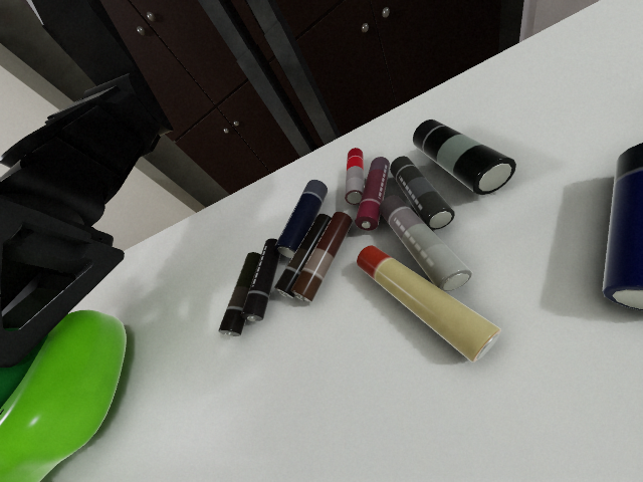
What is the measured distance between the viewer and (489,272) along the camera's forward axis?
6.1 cm

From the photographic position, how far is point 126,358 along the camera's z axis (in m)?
0.137

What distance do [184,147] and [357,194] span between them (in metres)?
1.514

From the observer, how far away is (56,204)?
173 mm

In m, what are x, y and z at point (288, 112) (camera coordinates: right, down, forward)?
(-0.096, -0.379, 0.600)

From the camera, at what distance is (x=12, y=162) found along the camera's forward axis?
19.7 cm

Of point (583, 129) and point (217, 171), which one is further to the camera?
point (217, 171)

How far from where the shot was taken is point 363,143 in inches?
5.90

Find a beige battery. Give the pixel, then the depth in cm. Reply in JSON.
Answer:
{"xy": [457, 322], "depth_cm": 4.9}

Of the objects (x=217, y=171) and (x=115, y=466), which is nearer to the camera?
(x=115, y=466)

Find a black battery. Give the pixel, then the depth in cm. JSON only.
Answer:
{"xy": [420, 192], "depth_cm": 7.9}

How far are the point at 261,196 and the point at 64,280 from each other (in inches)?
6.64

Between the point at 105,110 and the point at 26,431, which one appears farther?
the point at 105,110

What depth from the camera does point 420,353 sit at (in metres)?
0.058

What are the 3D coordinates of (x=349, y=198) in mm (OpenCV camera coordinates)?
(15, -22, 107)

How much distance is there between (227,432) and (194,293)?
96 millimetres

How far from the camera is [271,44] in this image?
0.485m

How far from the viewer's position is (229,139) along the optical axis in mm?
1170

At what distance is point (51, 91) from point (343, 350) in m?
1.867
